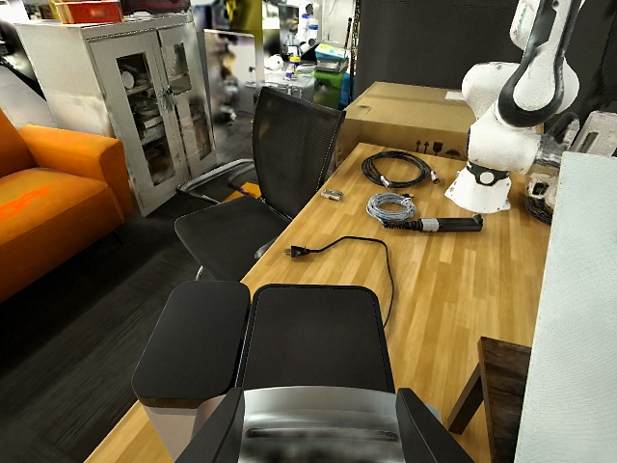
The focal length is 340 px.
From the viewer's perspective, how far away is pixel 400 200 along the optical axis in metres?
1.033

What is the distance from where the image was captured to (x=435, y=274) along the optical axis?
0.798 m

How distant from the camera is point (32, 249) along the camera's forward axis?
149.7cm

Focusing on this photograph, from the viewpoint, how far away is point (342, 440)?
111 mm

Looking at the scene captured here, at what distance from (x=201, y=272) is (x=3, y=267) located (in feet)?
2.572

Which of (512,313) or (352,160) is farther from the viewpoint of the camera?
(352,160)

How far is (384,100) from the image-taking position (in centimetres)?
160.1

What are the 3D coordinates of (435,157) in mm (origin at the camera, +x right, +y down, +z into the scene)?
(489, -285, 1317)

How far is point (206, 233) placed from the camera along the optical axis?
1.296m

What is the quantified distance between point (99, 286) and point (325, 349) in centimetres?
184.2

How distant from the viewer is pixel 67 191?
5.519ft

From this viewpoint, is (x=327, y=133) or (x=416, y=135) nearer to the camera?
(x=327, y=133)

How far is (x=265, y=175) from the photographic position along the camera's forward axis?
57.25 inches

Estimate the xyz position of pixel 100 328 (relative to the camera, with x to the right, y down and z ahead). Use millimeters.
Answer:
(-943, 440, 1550)

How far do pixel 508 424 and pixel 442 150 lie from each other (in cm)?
117.8

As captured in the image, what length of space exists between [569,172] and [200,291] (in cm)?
35.5

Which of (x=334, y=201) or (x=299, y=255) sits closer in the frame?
(x=299, y=255)

